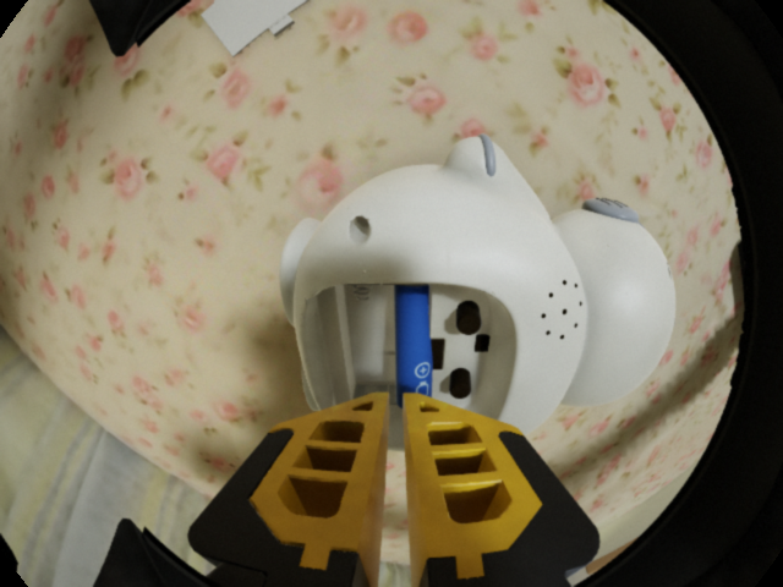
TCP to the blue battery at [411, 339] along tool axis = 1.9 centimetres
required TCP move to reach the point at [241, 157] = Left 7.8 centimetres, up 7.2 centimetres, forward 8.5 centimetres
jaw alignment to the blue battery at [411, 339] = Right 0.5 centimetres, up 1.1 centimetres
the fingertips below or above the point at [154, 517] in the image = Above
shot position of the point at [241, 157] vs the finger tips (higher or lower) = Higher
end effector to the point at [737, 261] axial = 10.3 centimetres
